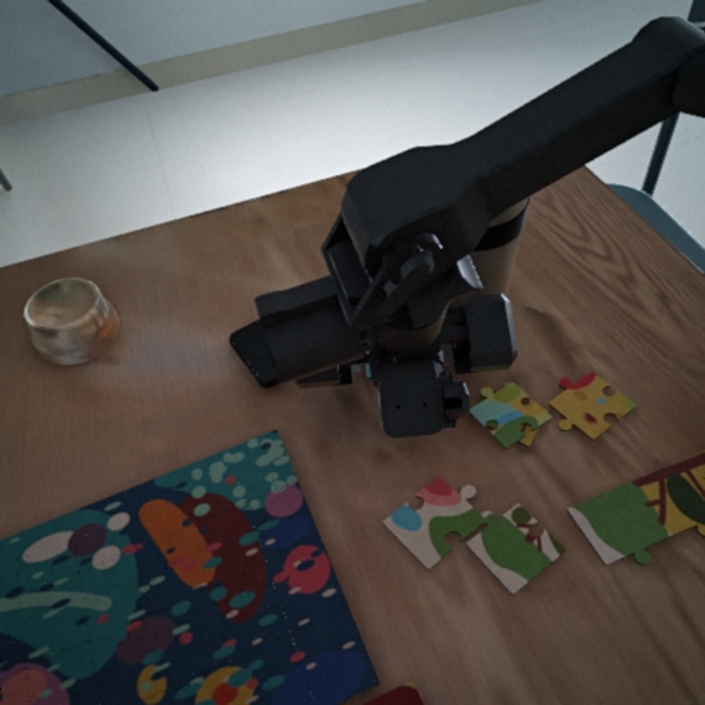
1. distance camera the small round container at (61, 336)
65.9 cm
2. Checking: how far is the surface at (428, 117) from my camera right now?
226.9 cm
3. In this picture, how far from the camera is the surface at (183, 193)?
209.5 cm
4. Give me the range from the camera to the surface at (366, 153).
216.2 cm
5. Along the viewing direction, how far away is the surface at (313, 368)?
45.3 cm
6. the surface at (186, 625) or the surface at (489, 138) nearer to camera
the surface at (489, 138)
